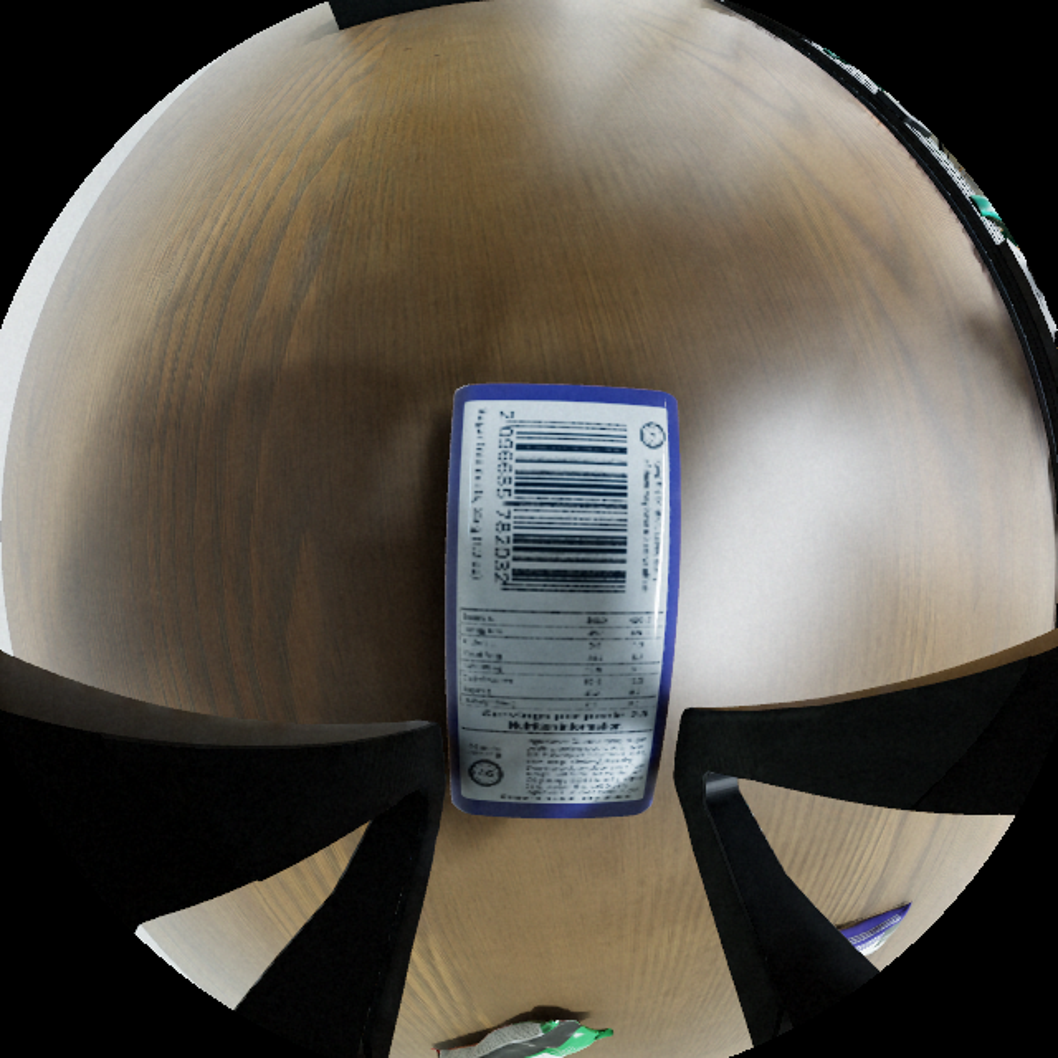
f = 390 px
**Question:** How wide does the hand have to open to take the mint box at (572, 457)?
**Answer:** 3.7 cm

